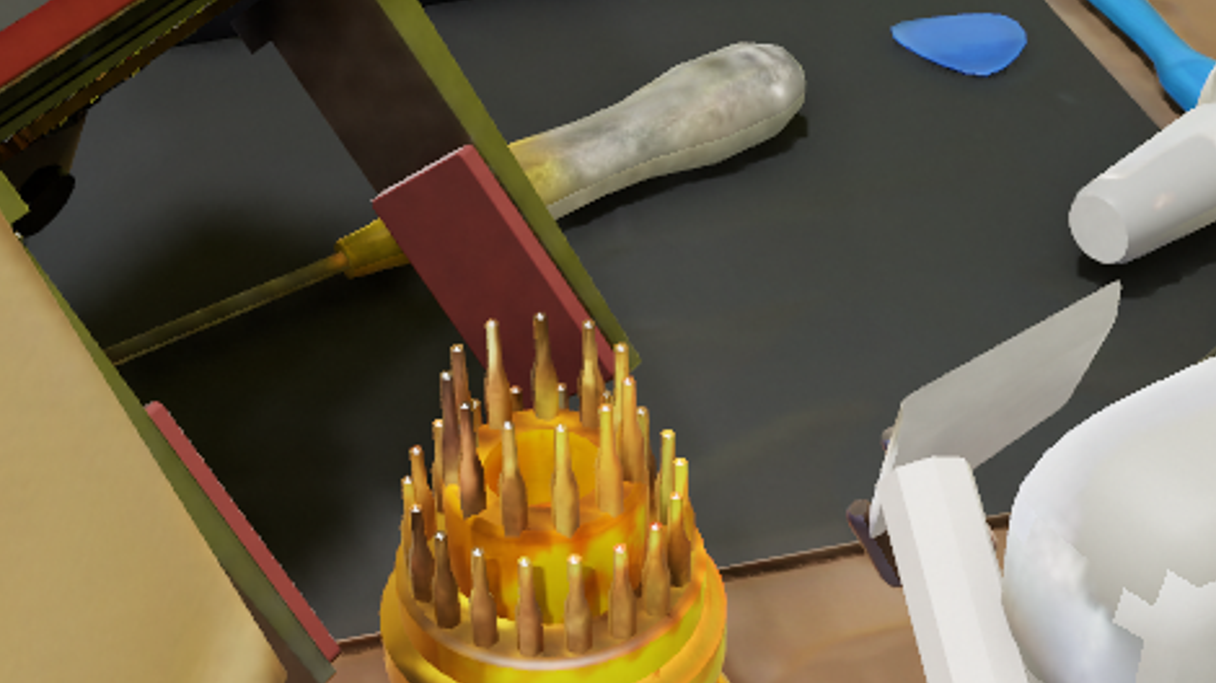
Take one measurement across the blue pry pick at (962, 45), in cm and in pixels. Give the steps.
Physical size ~ 2.7 cm
Edge pixels: (902, 45), (1024, 45)
Size in the image = 1024 - 902 = 122 px
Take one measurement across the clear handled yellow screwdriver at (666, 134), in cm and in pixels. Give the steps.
Physical size ~ 1.9 cm
Edge pixels: (645, 85), (682, 170)
Size in the image = sqrt((682 - 645)**2 + (170 - 85)**2) = 93 px
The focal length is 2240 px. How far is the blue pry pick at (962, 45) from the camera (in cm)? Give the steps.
Depth = focal length * physical size / size in the image = 2240 * 2.7 / 122 = 49.6 cm
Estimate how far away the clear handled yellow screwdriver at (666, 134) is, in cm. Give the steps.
Depth = focal length * physical size / size in the image = 2240 * 1.9 / 93 = 45.8 cm
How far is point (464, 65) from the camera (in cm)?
51.3
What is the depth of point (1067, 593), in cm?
22.4
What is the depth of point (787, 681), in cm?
35.5
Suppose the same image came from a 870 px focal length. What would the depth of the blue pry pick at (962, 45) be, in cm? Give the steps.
Depth = focal length * physical size / size in the image = 870 * 2.7 / 122 = 19.3 cm
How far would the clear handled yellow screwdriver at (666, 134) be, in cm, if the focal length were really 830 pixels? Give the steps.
Depth = focal length * physical size / size in the image = 830 * 1.9 / 93 = 17.0 cm
